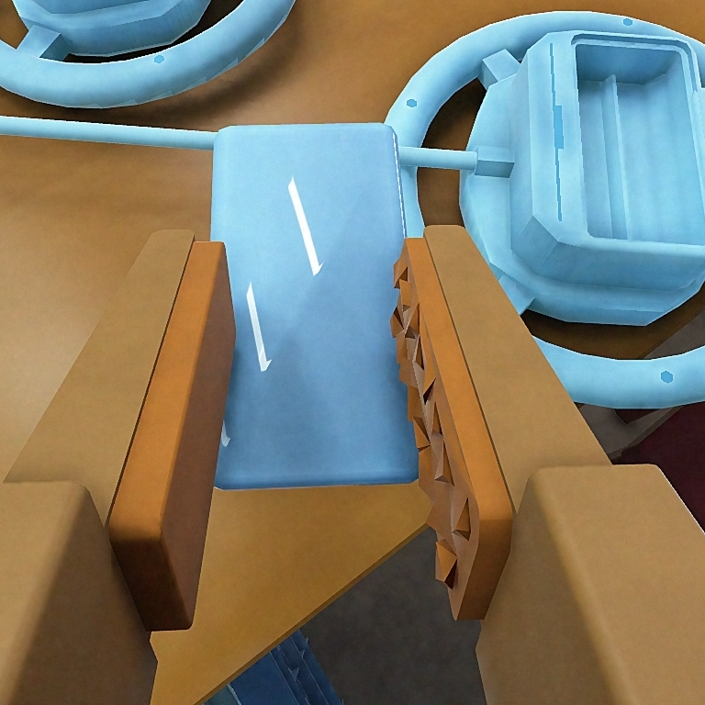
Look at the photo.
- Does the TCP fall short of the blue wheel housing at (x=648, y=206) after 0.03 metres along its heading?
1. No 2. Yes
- 2
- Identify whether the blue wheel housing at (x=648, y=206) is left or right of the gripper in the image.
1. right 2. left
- 1
